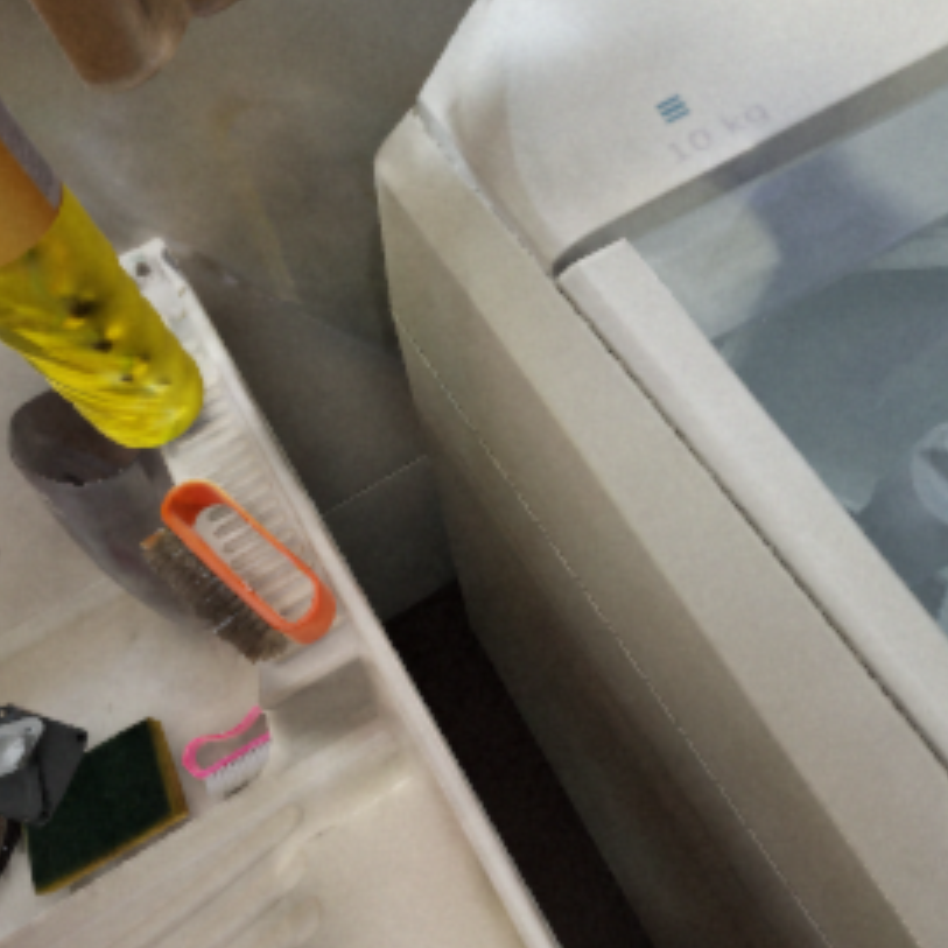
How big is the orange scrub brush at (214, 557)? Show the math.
Actual span ≈ 9.5 cm
Edge pixels: (161, 510), (311, 643)
Span in the image = √((311 − 161)² + (643 − 510)²) = 200 px
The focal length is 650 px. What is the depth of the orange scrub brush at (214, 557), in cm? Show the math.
Distance from the camera = focal length × actual span ÷ span in the image = 650 × 9.5 ÷ 200 = 30.9 cm
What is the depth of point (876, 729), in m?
0.21
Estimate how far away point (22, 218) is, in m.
0.23
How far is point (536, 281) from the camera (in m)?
0.28
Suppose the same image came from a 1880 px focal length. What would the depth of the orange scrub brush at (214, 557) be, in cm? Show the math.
Distance from the camera = focal length × actual span ÷ span in the image = 1880 × 9.5 ÷ 200 = 89.3 cm
